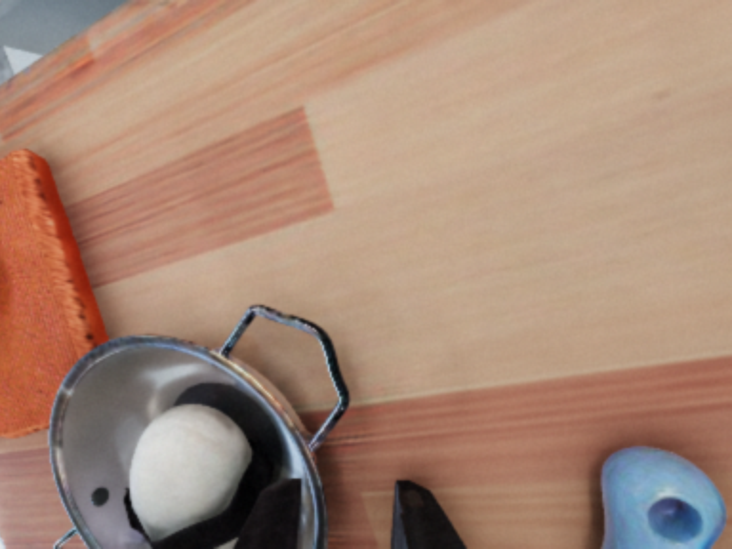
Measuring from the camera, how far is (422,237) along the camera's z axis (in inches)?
4.99

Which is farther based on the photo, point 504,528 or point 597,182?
point 504,528

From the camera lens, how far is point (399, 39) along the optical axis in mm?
117

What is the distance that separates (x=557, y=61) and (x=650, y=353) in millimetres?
74

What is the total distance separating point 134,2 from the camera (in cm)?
13.5

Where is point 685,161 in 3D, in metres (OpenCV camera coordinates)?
(0.071, -0.025, 0.107)

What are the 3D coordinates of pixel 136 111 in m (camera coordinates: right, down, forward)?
(-0.075, -0.053, 0.143)

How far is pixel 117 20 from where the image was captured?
5.42 inches

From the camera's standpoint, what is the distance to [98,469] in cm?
15.7

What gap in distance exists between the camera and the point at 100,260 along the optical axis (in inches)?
6.32

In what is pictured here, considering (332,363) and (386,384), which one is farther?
(386,384)

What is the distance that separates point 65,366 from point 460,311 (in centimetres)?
13.9

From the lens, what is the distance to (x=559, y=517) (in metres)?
0.134

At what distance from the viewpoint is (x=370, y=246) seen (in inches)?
5.17

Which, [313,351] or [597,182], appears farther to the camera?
[313,351]

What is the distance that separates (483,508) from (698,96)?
0.120 metres

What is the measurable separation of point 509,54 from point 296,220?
7.0 centimetres
